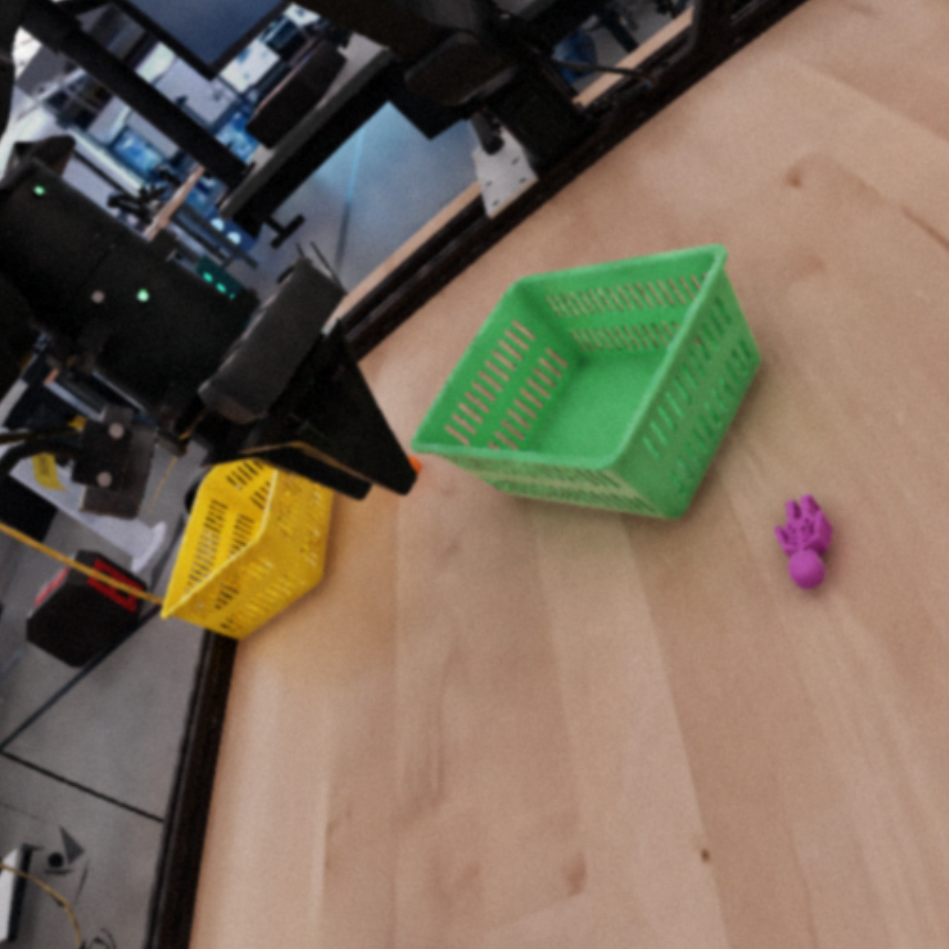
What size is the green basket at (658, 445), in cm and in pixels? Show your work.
Physical span ≈ 12.7 cm
Edges: (537, 498), (660, 253)
Apparent span = √((660 - 537)² + (498 - 253)²) = 274 px
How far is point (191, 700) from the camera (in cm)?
55.4
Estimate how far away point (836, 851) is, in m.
0.220
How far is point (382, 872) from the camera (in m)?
0.359
